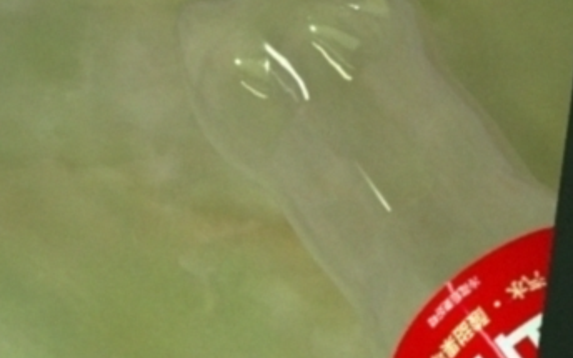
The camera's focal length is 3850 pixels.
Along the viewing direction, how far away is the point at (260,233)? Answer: 0.935 m from the camera.
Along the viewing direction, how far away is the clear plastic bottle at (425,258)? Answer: 0.856 m from the camera.
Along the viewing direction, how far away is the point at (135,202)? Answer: 0.946 m from the camera.
